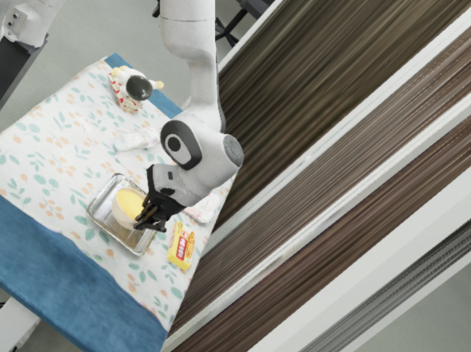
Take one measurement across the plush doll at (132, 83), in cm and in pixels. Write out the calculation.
Actual size ≈ 14.1 cm
Edge pixels: (112, 74), (152, 93)
Apparent size = √((152 - 112)² + (93 - 74)²) = 44 px
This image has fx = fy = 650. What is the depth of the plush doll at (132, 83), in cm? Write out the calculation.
Distance = focal length · actual size / apparent size = 650 · 14.1 / 44 = 208.3 cm
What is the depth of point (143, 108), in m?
2.146
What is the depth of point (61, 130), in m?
1.760
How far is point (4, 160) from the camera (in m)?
1.522
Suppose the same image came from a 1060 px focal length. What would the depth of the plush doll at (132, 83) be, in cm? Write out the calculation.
Distance = focal length · actual size / apparent size = 1060 · 14.1 / 44 = 339.7 cm
